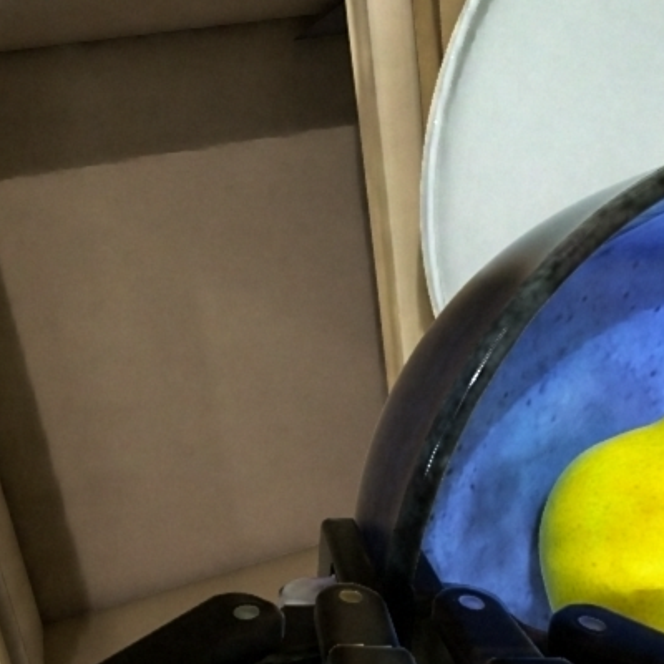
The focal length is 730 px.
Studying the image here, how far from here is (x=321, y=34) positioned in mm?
432

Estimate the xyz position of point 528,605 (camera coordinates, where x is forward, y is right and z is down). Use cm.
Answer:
(21.9, 5.9, 8.3)

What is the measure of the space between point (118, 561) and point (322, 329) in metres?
0.192

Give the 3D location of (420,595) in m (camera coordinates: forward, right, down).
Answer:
(0.130, 0.016, 0.048)

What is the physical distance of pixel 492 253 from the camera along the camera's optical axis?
286 mm

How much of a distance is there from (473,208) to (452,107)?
0.035 meters

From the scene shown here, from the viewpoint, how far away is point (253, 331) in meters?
0.444

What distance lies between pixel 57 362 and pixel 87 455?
5.8 centimetres

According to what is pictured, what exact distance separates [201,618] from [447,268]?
0.193 meters

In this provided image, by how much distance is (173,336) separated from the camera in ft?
1.396

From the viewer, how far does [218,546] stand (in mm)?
451

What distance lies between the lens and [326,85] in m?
0.445

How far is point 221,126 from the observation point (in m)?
0.424

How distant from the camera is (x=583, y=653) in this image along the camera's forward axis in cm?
11.2

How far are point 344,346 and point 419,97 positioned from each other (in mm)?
189

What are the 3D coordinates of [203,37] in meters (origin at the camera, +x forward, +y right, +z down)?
(0.415, -0.071, -0.156)

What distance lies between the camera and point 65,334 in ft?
1.317
